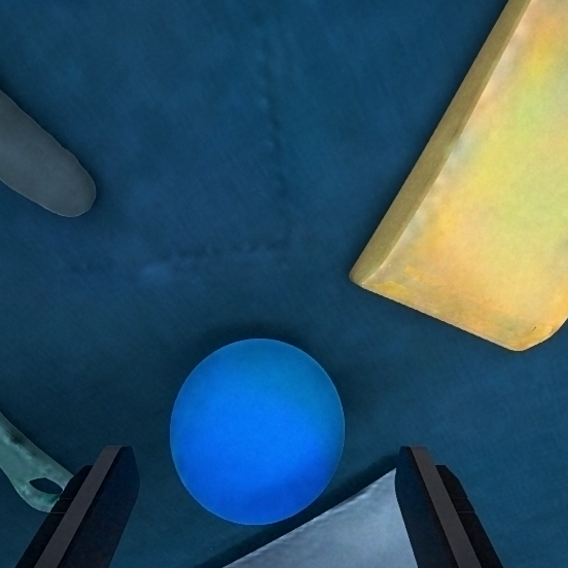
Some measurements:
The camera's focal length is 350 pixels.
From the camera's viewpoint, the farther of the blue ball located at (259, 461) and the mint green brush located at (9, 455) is the mint green brush.
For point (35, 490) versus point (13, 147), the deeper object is point (35, 490).
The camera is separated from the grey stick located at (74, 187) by 11.5 centimeters.
